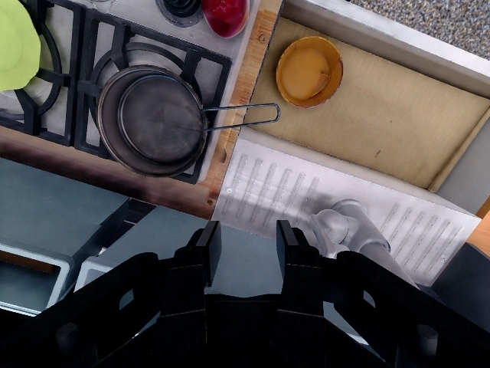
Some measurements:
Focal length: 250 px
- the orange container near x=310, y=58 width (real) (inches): 3
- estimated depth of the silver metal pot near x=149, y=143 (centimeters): 26
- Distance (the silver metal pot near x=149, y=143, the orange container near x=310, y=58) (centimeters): 23
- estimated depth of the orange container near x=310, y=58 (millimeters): 332
